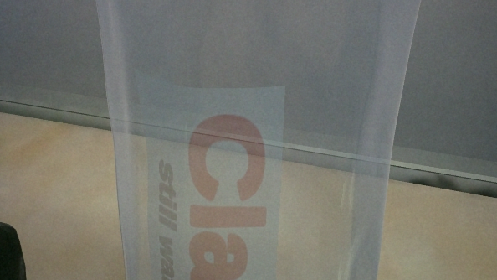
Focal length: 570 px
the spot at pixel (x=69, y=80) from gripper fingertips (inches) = 8.9
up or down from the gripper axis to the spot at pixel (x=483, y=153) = down
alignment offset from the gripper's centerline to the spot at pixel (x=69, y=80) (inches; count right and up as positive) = [-4.0, -2.1]
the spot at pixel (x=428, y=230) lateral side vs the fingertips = right
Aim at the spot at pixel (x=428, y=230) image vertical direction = down
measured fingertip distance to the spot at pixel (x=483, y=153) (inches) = 7.6
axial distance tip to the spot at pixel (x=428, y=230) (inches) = 2.4
